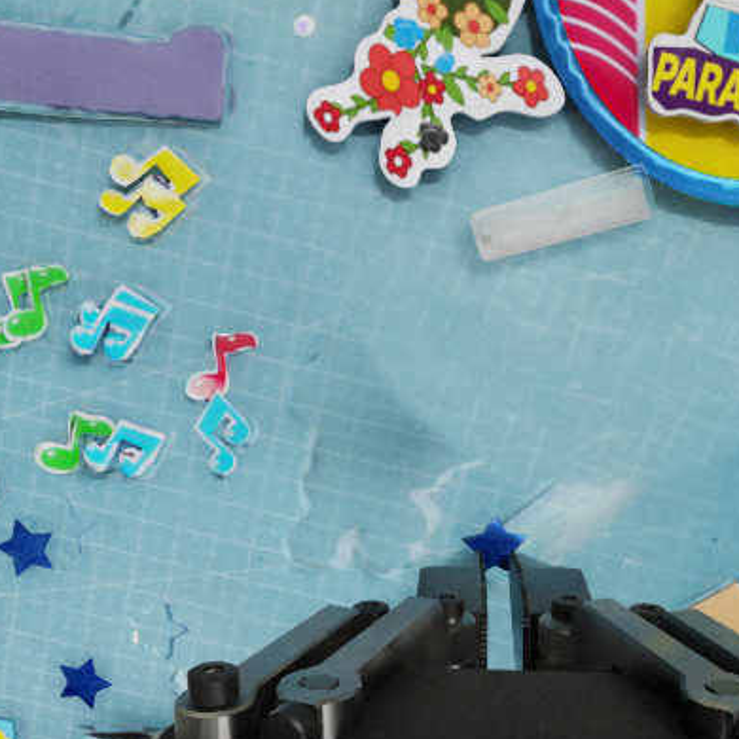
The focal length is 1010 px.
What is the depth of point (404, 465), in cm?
26.3
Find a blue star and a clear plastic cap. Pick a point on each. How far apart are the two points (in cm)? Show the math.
Blue star: pixel (493, 548), depth ≈ 23.6 cm
Clear plastic cap: pixel (618, 201), depth ≈ 23.5 cm
Gap across the image ≈ 8.6 cm
Depth gap = 23.6 - 23.5 = 0.1 cm
Distance = sqrt(gap across the image^2 + depth gap^2) = sqrt(8.6^2 + 0.1^2) = 8.6 cm
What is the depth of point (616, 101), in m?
0.236
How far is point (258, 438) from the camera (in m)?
0.263
